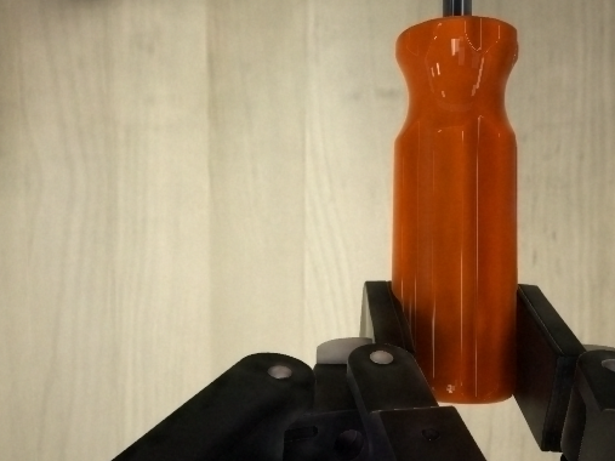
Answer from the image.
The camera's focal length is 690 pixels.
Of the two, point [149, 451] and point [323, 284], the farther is point [323, 284].
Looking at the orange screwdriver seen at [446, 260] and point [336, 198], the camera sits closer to the orange screwdriver seen at [446, 260].
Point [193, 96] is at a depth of 301mm.
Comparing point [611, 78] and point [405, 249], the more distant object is point [611, 78].
